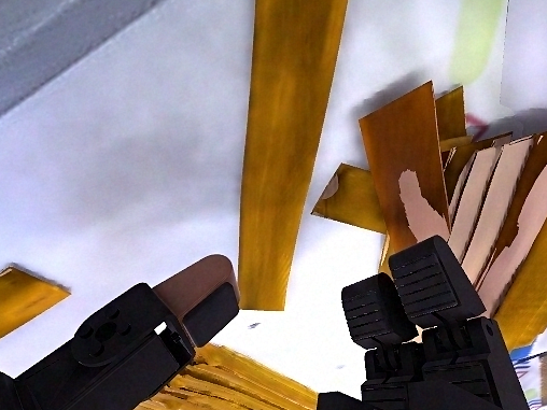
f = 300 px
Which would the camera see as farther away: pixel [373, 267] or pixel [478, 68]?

pixel [373, 267]

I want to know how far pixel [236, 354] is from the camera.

9.5 inches

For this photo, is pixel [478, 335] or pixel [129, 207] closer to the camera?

pixel [478, 335]

